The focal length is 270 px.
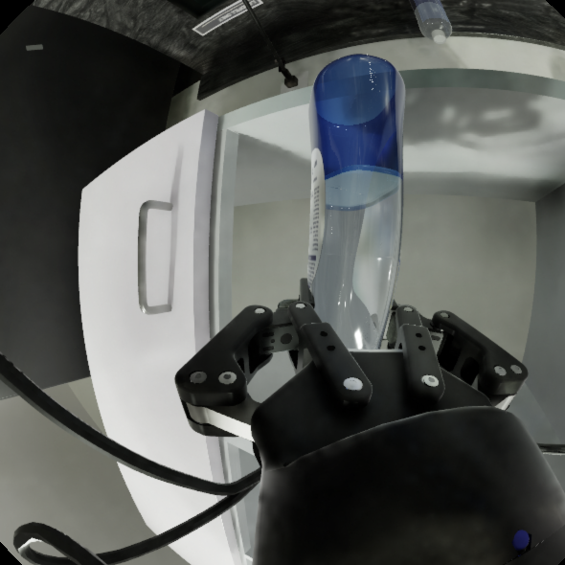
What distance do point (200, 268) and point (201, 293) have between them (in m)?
0.022

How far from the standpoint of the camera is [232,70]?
1.918 feet

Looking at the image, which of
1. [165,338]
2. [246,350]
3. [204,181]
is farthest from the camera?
[165,338]

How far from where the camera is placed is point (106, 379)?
38.1 cm

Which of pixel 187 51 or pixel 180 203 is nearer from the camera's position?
pixel 180 203

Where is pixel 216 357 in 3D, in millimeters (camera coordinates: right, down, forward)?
(-23, 26, 88)

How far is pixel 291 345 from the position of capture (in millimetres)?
125

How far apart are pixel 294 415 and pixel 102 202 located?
0.421 metres

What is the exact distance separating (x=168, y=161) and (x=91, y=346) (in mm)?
392

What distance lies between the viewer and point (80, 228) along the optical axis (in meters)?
0.407

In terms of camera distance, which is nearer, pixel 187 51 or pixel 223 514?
pixel 223 514

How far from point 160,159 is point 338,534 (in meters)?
0.307

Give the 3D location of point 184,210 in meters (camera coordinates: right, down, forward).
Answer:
(-0.088, -0.065, 0.221)

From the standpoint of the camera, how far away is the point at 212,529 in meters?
0.270

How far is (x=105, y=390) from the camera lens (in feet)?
1.295

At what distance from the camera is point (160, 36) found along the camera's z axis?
437 millimetres

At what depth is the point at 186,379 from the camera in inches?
3.05
